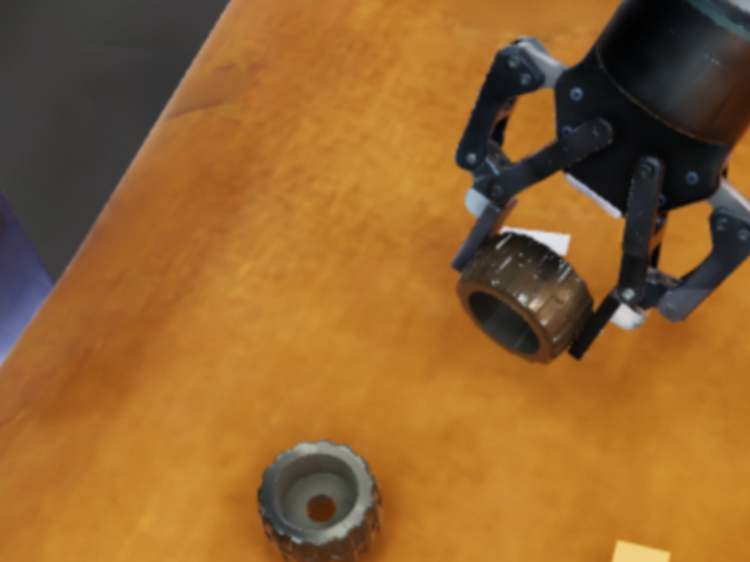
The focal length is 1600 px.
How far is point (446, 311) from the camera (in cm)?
84.5
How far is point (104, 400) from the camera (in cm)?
85.4
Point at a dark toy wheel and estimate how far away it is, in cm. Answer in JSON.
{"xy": [535, 313], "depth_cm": 71.1}
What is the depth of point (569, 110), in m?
0.689
